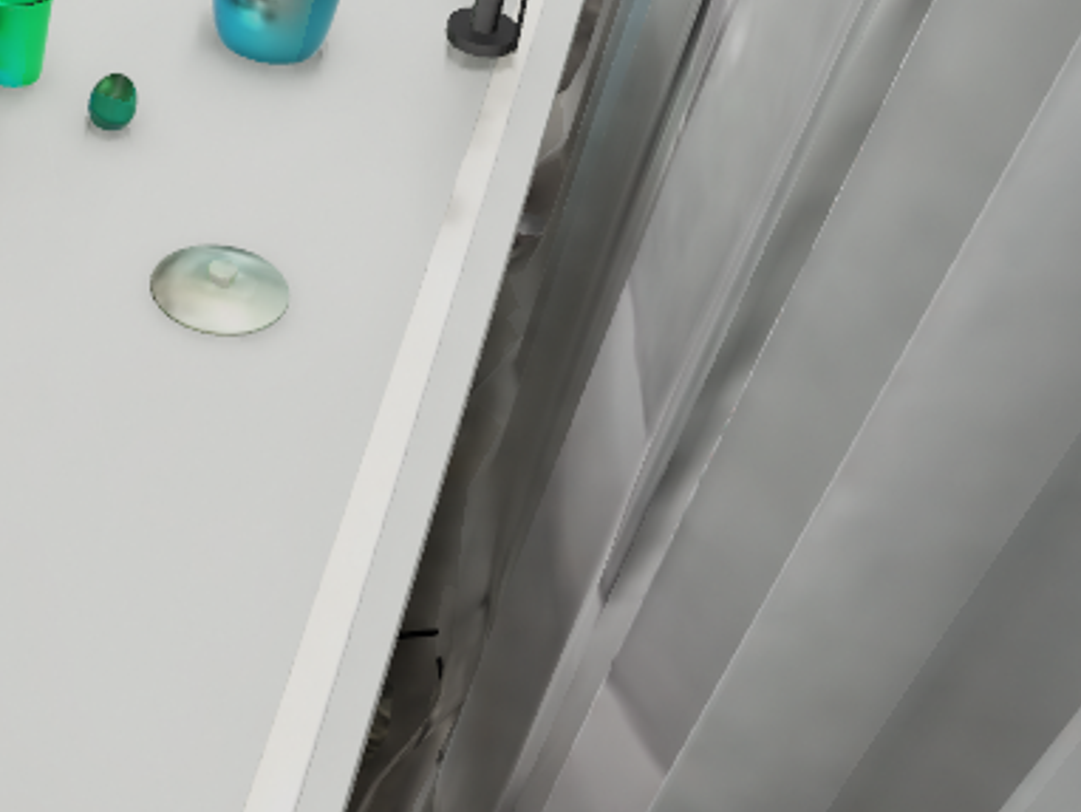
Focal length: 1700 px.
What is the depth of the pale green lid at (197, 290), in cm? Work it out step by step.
Actual size ≈ 9.0 cm
Edges: (149, 290), (288, 290)
Apparent size = 288 - 149 = 139 px
Depth = focal length * actual size / apparent size = 1700 * 9.0 / 139 = 110.1 cm
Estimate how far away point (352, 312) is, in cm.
110.7
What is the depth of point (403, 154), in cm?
126.6
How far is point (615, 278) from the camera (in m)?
1.49
